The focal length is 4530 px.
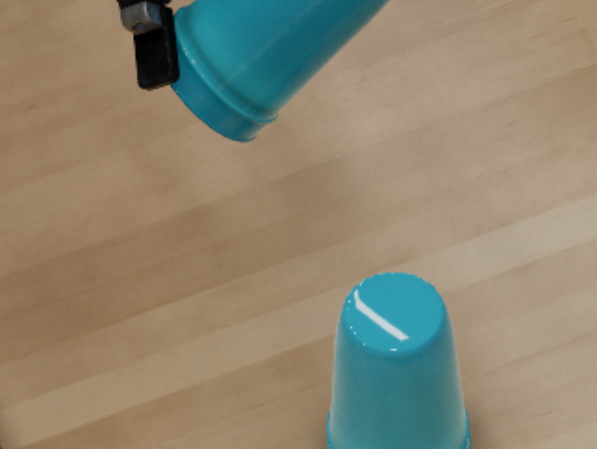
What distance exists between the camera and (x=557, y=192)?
2399 millimetres

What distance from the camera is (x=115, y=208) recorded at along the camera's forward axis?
7.887 feet

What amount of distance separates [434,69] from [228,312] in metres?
0.192

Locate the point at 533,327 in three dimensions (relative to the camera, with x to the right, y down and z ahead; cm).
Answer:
(12.2, 5.3, 234.8)

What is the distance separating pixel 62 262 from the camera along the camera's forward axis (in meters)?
2.385

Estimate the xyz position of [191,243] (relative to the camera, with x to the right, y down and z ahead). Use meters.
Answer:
(-0.056, 0.010, 2.388)

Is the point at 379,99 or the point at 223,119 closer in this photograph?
the point at 223,119

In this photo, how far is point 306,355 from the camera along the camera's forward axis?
2.344m

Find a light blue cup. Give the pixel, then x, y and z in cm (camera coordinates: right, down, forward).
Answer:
(245, 56), at (-2.6, -8.2, 220.2)

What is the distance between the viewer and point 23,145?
2.431 metres

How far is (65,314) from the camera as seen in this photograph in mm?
2365

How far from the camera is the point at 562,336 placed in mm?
2344

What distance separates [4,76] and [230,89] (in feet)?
0.921

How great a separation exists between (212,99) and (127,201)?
208 mm

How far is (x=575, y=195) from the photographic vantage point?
239.7 cm

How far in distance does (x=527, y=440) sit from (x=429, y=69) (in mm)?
245

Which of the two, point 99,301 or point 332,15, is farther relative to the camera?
point 99,301
